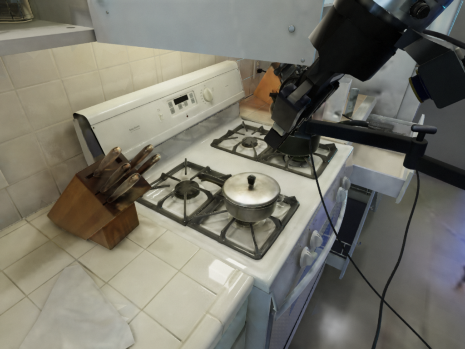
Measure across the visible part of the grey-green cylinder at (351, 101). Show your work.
Actual span ~ 13.8 cm
Opposite edges: (347, 116), (355, 88)
Apparent span = sqrt((355 - 347)**2 + (116 - 88)**2) = 29 px
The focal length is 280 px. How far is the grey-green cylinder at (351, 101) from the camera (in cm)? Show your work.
Depth = focal length * actual span / apparent span = 280 * 13.8 / 29 = 133.2 cm
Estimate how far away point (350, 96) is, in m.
1.33
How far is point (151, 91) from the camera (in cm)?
88.5
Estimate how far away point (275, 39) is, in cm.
38.0
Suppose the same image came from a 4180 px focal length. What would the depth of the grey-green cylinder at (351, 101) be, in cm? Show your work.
Depth = focal length * actual span / apparent span = 4180 * 13.8 / 29 = 1989.1 cm
